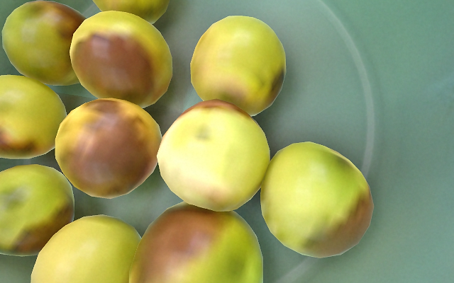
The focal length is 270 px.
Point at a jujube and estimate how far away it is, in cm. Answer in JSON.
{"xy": [198, 153], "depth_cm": 9.3}
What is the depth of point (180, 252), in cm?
8.9
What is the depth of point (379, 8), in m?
0.12
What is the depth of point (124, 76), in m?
0.12
